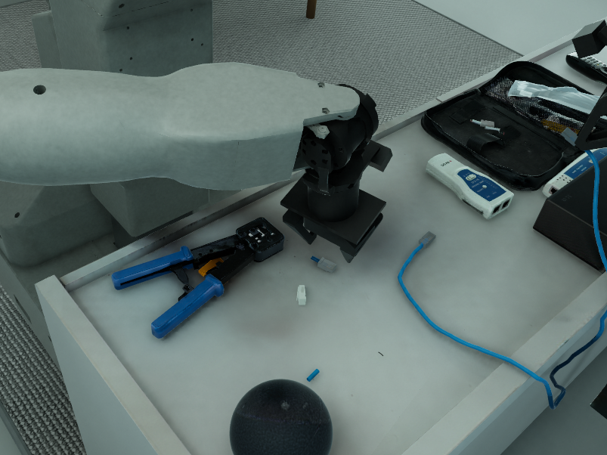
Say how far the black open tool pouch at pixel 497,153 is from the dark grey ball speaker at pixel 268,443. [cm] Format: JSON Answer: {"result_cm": 66.3}
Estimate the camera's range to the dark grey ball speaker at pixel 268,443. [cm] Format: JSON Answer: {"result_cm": 54.6}
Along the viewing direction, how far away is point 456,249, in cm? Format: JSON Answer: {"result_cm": 85.8}
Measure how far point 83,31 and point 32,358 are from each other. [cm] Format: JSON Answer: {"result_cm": 78.4}
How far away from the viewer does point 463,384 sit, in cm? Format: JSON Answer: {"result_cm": 70.3}
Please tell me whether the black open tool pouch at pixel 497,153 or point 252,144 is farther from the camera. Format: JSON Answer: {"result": "black open tool pouch at pixel 497,153"}
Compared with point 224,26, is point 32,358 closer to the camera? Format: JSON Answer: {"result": true}
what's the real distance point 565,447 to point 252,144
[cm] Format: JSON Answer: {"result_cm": 109.3}
